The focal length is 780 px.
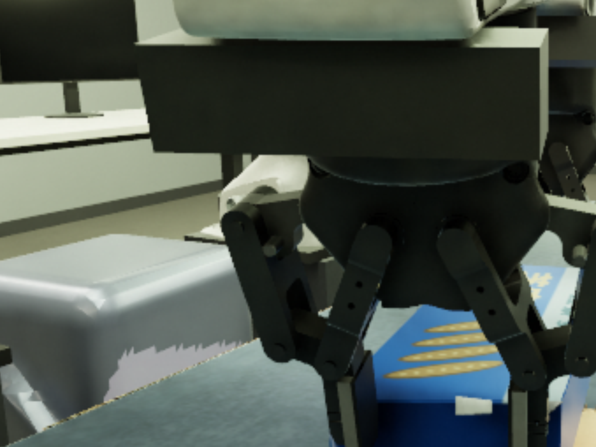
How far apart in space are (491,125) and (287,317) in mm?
140

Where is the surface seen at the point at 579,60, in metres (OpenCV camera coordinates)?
(0.160, -0.094, 0.423)

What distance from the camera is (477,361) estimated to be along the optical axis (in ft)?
1.119

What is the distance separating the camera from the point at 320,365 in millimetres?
290

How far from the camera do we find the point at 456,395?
1.019 ft

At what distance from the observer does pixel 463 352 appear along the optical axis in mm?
354

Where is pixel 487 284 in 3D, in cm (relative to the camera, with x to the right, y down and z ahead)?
(6.2, 2.0, 24.8)

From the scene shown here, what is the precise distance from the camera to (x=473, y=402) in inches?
11.64

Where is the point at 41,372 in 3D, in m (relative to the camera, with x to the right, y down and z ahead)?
(-0.215, 0.133, 0.808)

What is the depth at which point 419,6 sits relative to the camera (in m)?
0.153

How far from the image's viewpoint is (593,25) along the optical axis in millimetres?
416

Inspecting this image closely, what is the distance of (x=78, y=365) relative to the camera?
77.6 centimetres

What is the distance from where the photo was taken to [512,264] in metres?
0.250
